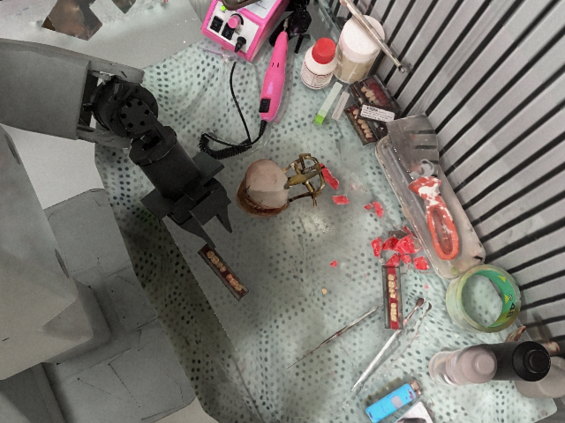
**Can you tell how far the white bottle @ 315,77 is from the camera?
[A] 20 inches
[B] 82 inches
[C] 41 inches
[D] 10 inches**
[C]

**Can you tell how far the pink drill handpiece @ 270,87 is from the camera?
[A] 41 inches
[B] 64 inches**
[A]

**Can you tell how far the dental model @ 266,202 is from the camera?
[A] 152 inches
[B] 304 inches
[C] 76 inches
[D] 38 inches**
[D]

